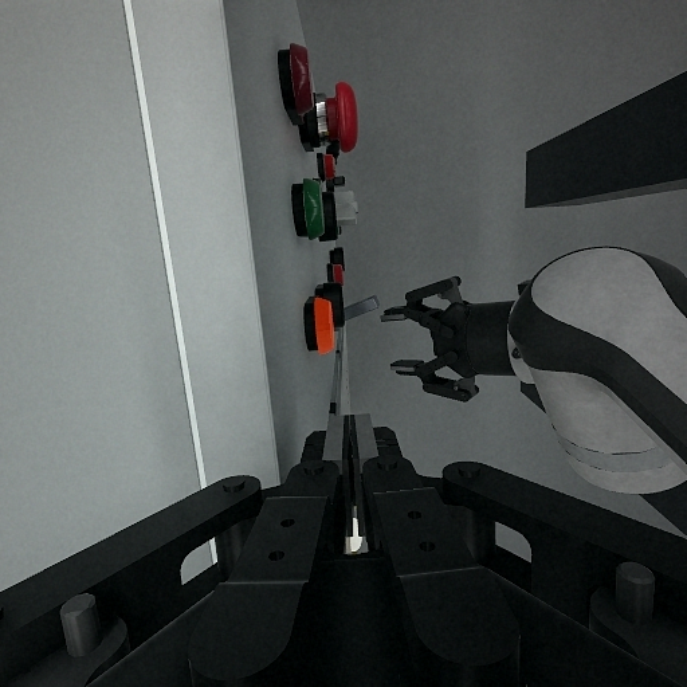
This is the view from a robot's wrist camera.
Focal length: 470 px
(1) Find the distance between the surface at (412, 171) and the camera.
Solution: 1.68 m.
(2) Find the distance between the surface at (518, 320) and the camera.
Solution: 0.30 m.
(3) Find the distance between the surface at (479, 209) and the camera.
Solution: 1.70 m.
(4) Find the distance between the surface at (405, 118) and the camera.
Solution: 1.64 m.
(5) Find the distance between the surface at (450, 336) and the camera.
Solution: 0.49 m.
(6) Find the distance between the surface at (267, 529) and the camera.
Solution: 0.08 m.
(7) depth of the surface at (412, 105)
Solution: 1.63 m.
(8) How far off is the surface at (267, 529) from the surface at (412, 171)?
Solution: 1.74 m.
